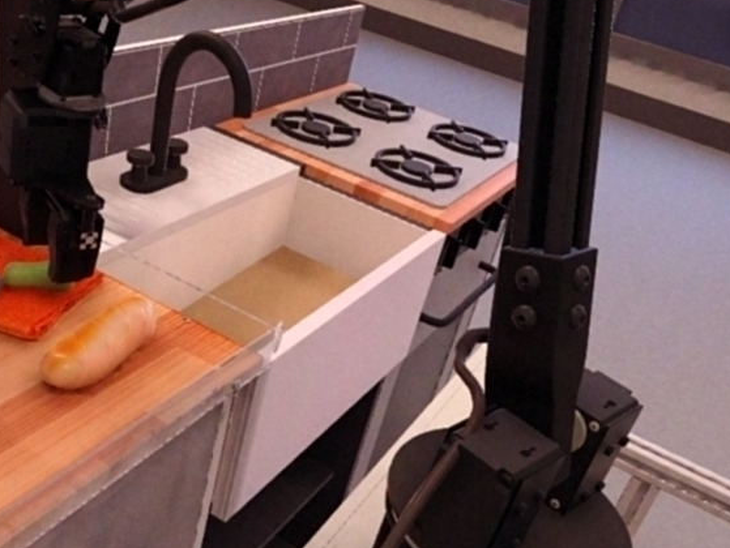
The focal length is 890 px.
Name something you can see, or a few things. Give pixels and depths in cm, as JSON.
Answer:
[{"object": "toy bread roll", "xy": [131, 320], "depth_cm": 54.3}]

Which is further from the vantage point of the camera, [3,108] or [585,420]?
[3,108]

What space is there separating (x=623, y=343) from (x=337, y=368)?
1251 mm

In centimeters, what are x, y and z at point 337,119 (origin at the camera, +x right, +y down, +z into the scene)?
(-3.3, -17.5, 103.5)

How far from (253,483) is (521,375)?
15.88 inches

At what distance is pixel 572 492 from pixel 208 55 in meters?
0.67

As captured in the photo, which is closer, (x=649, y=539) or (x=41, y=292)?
(x=41, y=292)

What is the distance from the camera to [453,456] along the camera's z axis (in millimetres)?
307

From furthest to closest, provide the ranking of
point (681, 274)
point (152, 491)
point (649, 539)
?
1. point (681, 274)
2. point (649, 539)
3. point (152, 491)

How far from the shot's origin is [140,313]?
0.55m

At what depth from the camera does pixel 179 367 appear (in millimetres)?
555

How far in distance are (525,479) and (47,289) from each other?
0.39 meters

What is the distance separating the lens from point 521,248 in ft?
1.04

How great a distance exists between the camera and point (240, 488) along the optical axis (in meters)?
0.66

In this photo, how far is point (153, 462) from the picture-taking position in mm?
543

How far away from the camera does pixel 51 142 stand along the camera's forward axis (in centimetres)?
49.9

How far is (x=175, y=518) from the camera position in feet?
2.00

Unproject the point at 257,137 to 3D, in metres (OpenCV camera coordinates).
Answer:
(-0.115, -0.145, 0.957)
